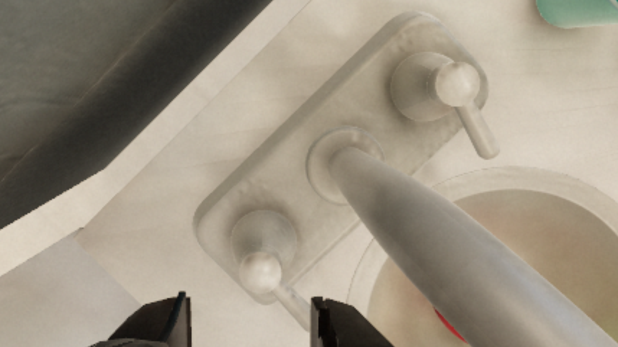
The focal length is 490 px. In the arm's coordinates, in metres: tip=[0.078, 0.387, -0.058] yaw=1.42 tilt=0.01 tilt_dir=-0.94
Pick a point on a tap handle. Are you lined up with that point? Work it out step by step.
Tap handle: at (258, 232)
Where the gripper would land: (257, 280)
Error right in the picture ≈ -0.001 m
Error up in the picture ≈ 0.013 m
Picture right, in the arm's axes = (cos(yaw), sin(yaw)) = (cos(1.42), sin(1.42)) = (0.150, 0.989)
Picture up, in the arm's axes = (-sin(yaw), cos(yaw)) = (-0.989, 0.150)
Move = error right × picture right + error up × picture up = -0.001 × (0.150, 0.989) + 0.013 × (-0.989, 0.150) = (-0.013, 0.001) m
Goal = tip + move = (0.078, 0.387) + (-0.013, 0.001) = (0.065, 0.388) m
Length of the move = √((-0.013)² + 0.001²) = 0.013 m
Lined up (within 0.02 m)? 0.013 < 0.02, so yes
